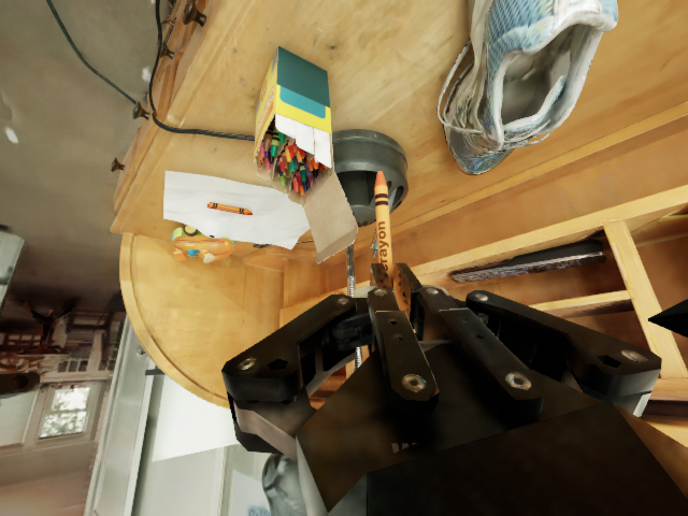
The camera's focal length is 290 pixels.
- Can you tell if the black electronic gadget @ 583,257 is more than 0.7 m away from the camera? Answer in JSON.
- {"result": false}
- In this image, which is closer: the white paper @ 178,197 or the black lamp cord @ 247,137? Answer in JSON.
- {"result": "black lamp cord"}
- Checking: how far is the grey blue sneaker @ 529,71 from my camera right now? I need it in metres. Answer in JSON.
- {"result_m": 0.299}
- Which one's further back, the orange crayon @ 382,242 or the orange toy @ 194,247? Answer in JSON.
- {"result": "orange toy"}
